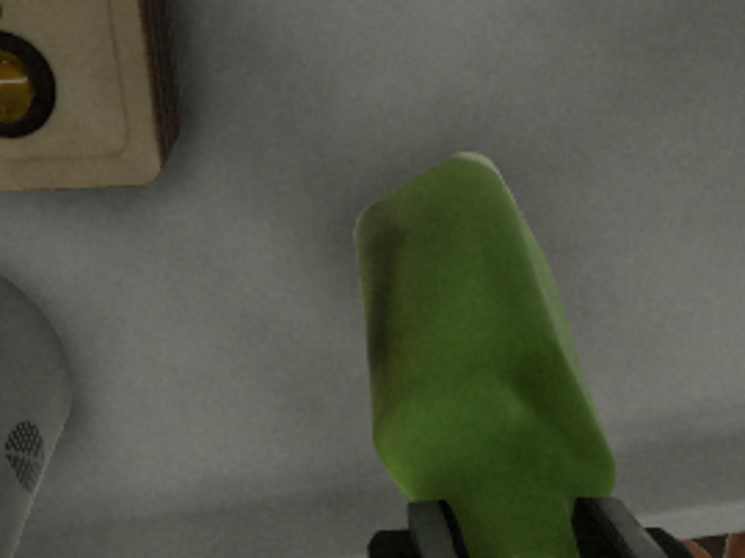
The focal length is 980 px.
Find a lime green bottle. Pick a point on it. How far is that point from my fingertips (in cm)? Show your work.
Where the fingertips would meet: pixel (505, 554), depth ≈ 16.5 cm
Lime green bottle: pixel (489, 291), depth ≈ 17.1 cm
Ahead = object depth − fingertip depth = 17.1 − 16.5 = 0.6 cm
Right of the fingertips ≈ -0.1 cm
Down from the fingertips ≈ -4.5 cm
Distance = √(ahead² + right² + down²) = √(0.6² + (-0.1)² + (-4.5)²) = 4.5 cm
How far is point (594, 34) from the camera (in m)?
0.232
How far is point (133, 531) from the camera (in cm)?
31.9
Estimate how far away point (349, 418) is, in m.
0.298
